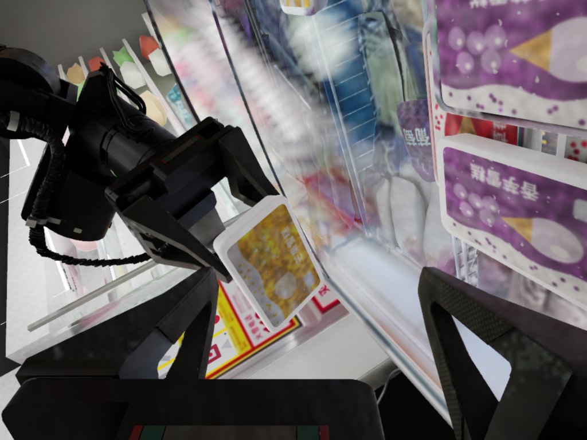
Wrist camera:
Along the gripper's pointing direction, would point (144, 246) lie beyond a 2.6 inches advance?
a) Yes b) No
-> a
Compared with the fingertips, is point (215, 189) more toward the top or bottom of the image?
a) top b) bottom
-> a
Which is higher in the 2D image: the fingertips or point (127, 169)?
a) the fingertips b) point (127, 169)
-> b
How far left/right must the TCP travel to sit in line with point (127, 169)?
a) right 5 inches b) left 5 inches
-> b
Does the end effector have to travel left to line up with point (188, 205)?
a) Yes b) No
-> a
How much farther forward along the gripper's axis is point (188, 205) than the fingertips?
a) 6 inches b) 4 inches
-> a
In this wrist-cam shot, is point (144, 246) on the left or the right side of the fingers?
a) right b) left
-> b
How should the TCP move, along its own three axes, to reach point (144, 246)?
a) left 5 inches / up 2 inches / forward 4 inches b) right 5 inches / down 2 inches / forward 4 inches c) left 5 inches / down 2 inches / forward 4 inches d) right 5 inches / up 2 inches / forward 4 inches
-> c
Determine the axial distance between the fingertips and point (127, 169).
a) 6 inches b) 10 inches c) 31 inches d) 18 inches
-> a
